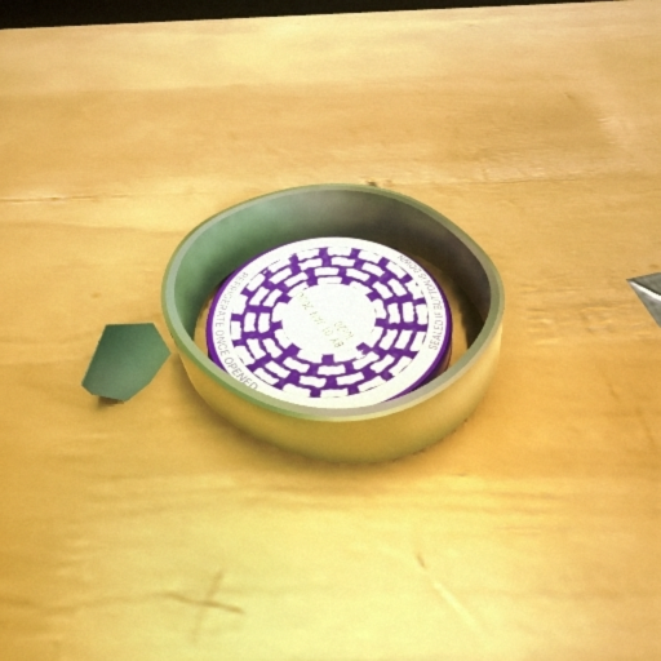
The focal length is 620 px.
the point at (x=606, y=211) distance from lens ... 8.0 inches.
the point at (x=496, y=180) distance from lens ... 8.5 inches.
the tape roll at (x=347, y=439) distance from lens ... 5.2 inches.
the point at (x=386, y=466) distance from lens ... 5.7 inches.
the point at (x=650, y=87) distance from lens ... 10.0 inches.
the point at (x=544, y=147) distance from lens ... 9.0 inches.
